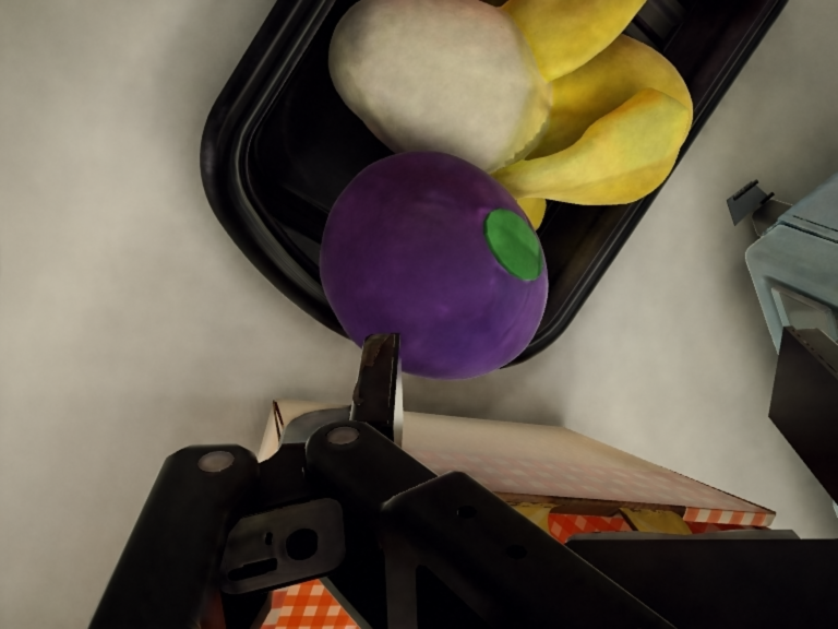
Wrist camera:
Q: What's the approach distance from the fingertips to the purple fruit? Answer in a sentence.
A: Depth-wise, along the approach, the purple fruit lies in front of the fingers by 3.7 centimeters.
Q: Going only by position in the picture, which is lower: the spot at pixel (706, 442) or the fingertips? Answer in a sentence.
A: The spot at pixel (706, 442) is lower in the picture.
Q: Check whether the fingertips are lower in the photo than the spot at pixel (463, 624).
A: No.
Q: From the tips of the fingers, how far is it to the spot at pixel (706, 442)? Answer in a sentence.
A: From the end effector fingertips to the spot at pixel (706, 442) it is 25.7 centimeters.
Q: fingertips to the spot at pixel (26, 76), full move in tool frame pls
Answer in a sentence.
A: In the end effector's own frame, reaching the spot at pixel (26, 76) takes a move of 14.9 centimeters to the left, 4.9 centimeters up and 7.7 centimeters forward.
